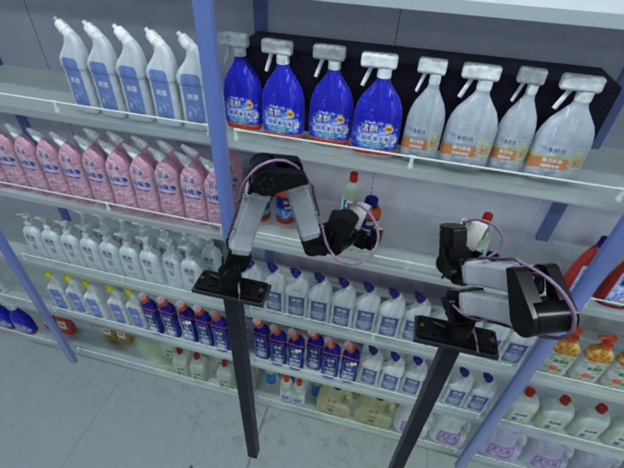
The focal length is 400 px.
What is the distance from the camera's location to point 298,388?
1855 millimetres

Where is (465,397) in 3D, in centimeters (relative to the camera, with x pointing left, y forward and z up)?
(-62.5, 161.5, -66.5)

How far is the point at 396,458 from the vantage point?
1.500m

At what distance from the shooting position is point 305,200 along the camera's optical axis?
0.960 m

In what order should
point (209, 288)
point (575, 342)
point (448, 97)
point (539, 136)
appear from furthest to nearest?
point (575, 342), point (209, 288), point (448, 97), point (539, 136)

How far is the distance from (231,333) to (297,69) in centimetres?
79.5

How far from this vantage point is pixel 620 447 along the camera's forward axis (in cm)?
151.8

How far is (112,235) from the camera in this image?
1.634 metres

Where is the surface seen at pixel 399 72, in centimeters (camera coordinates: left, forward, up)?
(-21.5, 98.0, 39.7)

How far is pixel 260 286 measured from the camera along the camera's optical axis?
3.688 feet

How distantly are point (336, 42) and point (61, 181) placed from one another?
1.028m

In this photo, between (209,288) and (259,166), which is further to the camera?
(209,288)

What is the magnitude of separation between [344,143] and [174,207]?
62.0cm

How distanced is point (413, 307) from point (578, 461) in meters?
1.123

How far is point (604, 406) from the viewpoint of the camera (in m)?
1.459

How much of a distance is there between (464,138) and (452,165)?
0.075 m

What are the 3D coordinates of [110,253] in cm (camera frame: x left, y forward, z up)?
(79.5, 156.6, -7.8)

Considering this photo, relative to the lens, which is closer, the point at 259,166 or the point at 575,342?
the point at 259,166

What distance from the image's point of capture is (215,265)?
1.576 meters

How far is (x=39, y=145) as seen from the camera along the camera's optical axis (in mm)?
1289

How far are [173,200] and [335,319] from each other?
706 millimetres

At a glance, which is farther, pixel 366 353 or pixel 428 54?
pixel 366 353

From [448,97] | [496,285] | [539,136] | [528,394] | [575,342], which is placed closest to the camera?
[496,285]
